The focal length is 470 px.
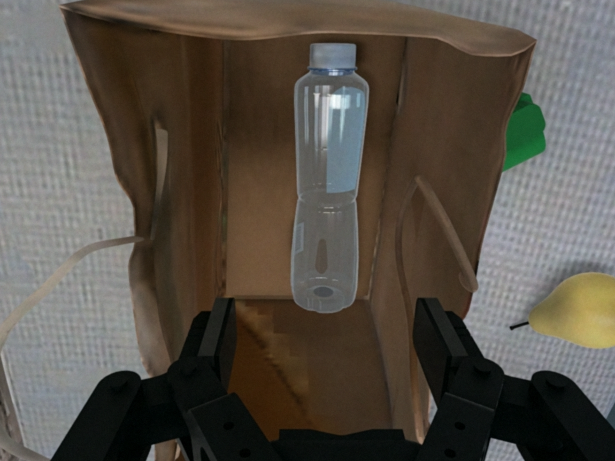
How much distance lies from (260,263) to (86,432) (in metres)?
0.371

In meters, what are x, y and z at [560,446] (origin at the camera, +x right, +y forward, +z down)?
(0.072, 0.135, 0.061)

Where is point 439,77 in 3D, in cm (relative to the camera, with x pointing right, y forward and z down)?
(8.7, 31.2, -10.0)

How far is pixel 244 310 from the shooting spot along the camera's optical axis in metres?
0.484

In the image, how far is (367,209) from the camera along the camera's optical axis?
18.22 inches

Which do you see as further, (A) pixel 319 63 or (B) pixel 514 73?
(A) pixel 319 63

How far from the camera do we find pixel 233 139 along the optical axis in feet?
1.414

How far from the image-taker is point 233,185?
0.449 meters

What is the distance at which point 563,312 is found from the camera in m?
0.464

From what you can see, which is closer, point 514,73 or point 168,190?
point 514,73

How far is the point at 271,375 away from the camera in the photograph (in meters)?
0.395

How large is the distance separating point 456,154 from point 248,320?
28.5 centimetres

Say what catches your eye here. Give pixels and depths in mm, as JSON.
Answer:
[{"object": "clear water bottle", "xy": [331, 147], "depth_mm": 375}, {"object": "yellow fruit", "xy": [612, 322], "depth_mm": 439}]

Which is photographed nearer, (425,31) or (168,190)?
(425,31)

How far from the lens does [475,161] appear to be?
0.218m

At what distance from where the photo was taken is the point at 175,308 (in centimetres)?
26.2

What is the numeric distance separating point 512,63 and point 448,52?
0.120 metres

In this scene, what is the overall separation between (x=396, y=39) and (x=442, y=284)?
244 mm
